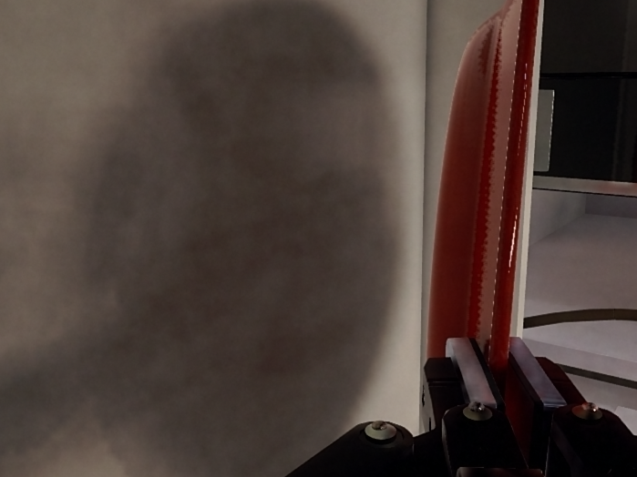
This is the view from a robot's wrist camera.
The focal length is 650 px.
what depth is the red plate at pixel 496,191 at 157 mm from the camera.
depth check: the point at 539,309 vs the point at 516,243, which is farther It's the point at 539,309.
Determine the distance from the point at 46,167 to the red plate at pixel 496,191. I'd say 157 mm.
Find the depth of the point at 32,47. Somewhere near 223 mm.
Which one is more distant from the lens: the point at 46,167 or the point at 348,76? The point at 348,76 is the farther one.
